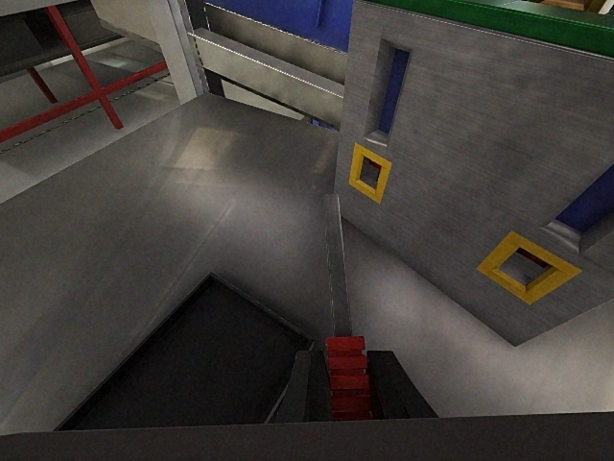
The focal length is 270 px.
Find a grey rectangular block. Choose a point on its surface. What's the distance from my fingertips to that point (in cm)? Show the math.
Where the fingertips would meet: pixel (344, 366), depth: about 13.7 cm
Grey rectangular block: pixel (517, 114), depth: about 11.2 cm
Forward = object depth - fingertip depth = 11.2 - 13.7 = -2.5 cm
Right of the fingertips: about 6.9 cm
Down from the fingertips: about -11.7 cm
Straight-line distance = sqrt(forward^2 + right^2 + down^2) = sqrt((-2.5)^2 + 6.9^2 + (-11.7)^2) = 13.8 cm
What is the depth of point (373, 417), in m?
0.113
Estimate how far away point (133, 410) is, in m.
0.155
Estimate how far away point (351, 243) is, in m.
0.234
